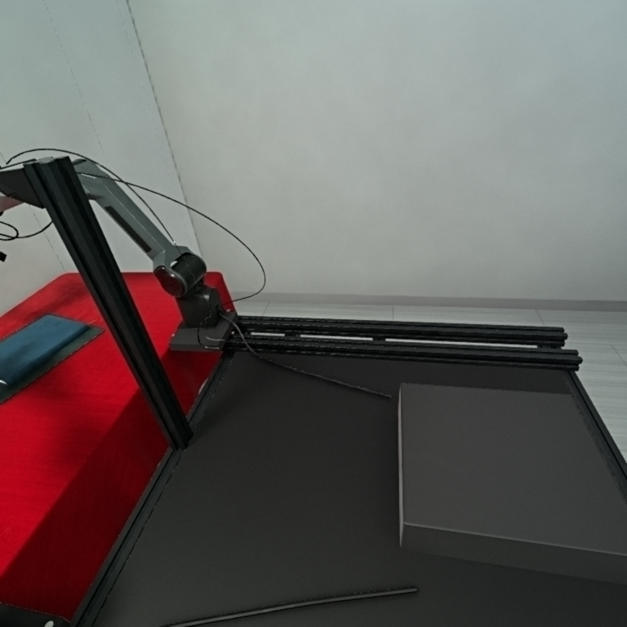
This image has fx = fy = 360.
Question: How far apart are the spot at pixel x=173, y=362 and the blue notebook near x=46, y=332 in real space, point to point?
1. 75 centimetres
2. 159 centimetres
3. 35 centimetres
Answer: 3

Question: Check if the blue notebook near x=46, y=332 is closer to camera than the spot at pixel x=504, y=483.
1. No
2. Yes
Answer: 1

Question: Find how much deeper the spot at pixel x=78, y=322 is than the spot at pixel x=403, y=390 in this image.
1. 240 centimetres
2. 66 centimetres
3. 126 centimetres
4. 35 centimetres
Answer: 4

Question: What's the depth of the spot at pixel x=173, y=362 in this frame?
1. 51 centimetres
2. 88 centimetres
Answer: 2

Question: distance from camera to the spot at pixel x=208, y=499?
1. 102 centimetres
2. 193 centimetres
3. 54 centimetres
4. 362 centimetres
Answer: 3

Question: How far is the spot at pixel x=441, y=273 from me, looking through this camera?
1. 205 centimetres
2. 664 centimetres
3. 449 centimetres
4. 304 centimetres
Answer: 1

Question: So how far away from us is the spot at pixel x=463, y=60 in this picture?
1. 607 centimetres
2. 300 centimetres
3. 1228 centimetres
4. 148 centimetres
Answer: 4

